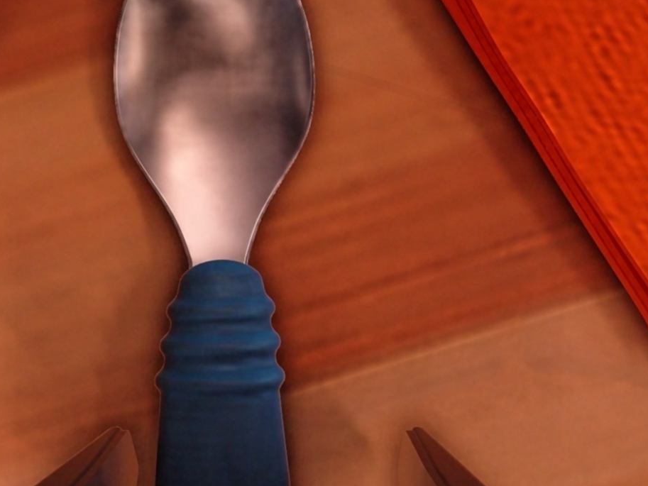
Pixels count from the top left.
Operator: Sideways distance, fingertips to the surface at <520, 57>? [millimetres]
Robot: 38mm to the right
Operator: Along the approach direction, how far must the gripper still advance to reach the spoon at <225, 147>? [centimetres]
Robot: 3.6cm
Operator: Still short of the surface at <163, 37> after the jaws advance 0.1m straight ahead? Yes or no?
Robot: no
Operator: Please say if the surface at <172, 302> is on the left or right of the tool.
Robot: left
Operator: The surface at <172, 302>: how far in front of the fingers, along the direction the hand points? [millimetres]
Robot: 14mm
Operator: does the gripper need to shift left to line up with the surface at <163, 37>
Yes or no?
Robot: yes
